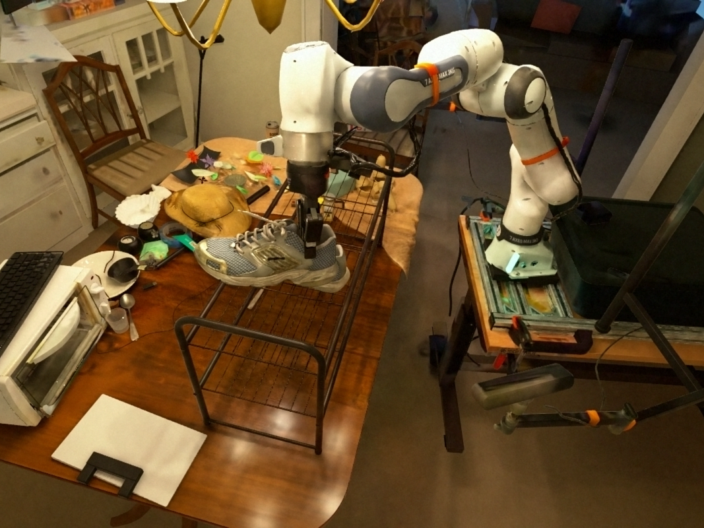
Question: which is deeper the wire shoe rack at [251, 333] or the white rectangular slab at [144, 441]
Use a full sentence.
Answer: Comparing the white rectangular slab at [144, 441] and the wire shoe rack at [251, 333], the more distant object is the white rectangular slab.

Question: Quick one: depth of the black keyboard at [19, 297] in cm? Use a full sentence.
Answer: The distance from the camera to the black keyboard at [19, 297] is 109.2 centimeters.

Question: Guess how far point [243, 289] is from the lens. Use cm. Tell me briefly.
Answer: Along the camera's viewing axis, point [243, 289] is 146.2 centimeters out.

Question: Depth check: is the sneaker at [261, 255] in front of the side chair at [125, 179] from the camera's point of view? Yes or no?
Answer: yes

